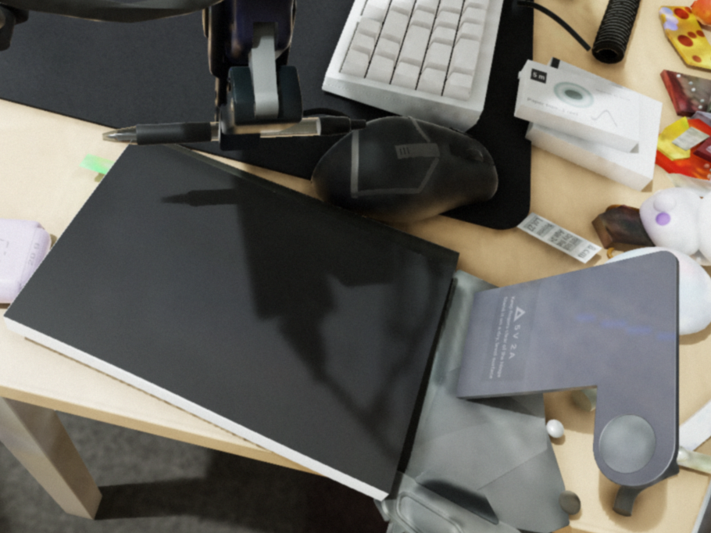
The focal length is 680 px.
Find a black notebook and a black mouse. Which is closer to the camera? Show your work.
Black notebook: at (286, 315), depth ≈ 38.0 cm
Black mouse: at (371, 177), depth ≈ 43.7 cm
Depths: 38.0 < 43.7
Answer: black notebook
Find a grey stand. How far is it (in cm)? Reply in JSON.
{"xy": [478, 425], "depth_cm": 37.9}
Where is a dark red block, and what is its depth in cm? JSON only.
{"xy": [700, 92], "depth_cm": 57.9}
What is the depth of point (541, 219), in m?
0.475
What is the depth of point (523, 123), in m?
0.529
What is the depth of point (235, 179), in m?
0.427
